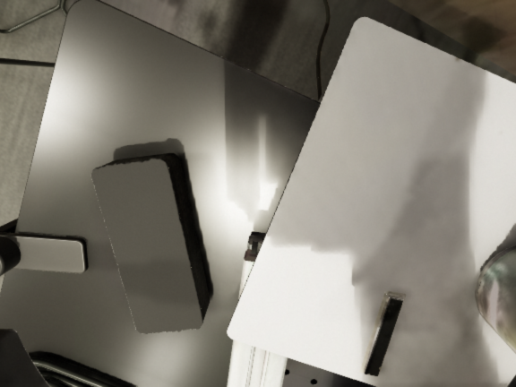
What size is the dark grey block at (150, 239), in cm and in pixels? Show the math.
True span ≈ 12.9 cm
Edge pixels: (133, 157), (170, 331)
Apparent span = √((170 - 133)² + (331 - 157)²) = 178 px
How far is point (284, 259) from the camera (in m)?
0.20
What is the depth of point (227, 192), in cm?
25.2
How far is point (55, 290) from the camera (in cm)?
27.7
